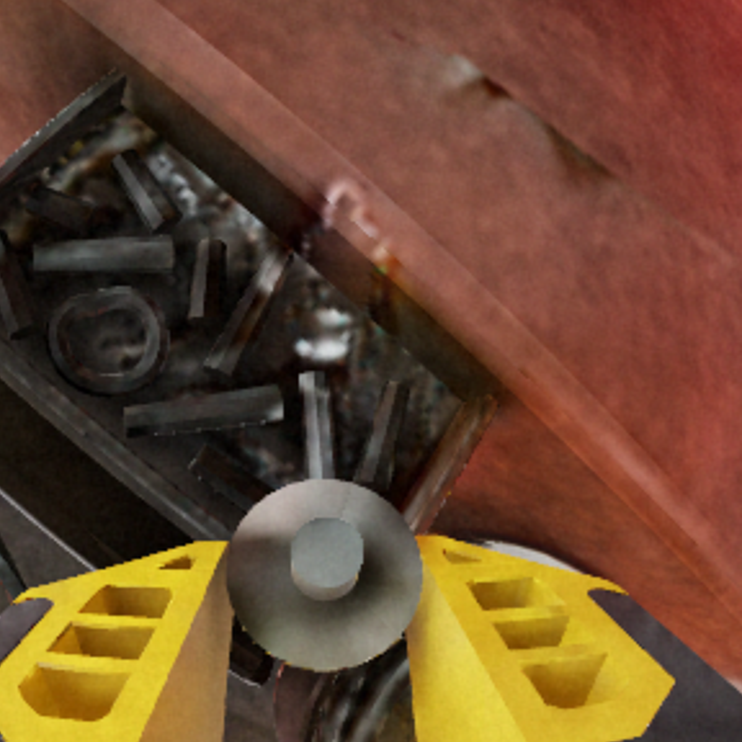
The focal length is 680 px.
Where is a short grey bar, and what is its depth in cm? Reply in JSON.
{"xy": [114, 256], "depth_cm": 16.5}
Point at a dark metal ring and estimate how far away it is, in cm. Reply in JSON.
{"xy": [148, 369], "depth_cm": 16.5}
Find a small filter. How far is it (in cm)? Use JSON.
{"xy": [336, 560], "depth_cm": 8.8}
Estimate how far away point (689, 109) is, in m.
0.243
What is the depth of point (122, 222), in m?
0.178
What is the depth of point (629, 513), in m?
0.196
